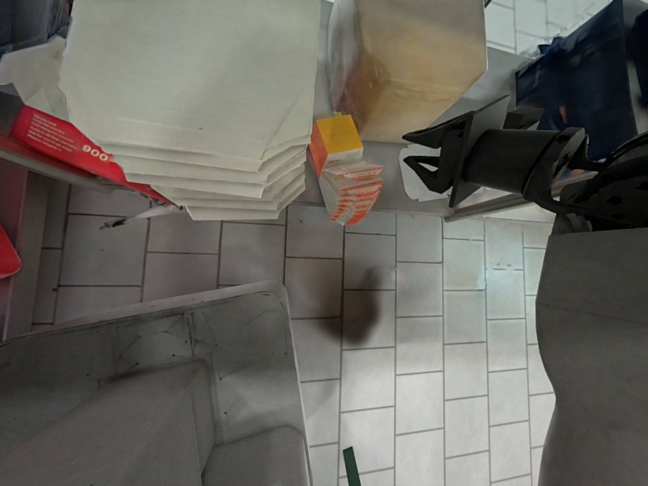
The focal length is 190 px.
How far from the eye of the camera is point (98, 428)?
9.45 inches

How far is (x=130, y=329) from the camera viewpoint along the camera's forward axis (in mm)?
360

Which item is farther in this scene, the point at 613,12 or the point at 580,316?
the point at 613,12

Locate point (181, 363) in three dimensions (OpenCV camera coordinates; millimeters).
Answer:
(-273, 231, 374)

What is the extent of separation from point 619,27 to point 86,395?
51.83 inches

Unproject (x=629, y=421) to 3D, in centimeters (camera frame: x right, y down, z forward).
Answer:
(16.9, 9.9, 10.8)

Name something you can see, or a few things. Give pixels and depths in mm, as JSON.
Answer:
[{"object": "dark blue package", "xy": [559, 78], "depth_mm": 550}]

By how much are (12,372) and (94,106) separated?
0.461 meters

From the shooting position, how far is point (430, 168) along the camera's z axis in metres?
0.594

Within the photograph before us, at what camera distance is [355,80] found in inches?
16.64

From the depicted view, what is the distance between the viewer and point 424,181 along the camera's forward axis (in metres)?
0.265

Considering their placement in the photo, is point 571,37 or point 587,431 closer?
point 587,431

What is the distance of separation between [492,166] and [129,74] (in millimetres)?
421

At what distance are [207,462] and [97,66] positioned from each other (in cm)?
61.0

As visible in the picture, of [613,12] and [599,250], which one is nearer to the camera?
[599,250]

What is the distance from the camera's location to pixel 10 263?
0.373m

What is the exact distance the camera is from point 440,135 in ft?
0.700

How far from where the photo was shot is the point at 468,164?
20.9 cm
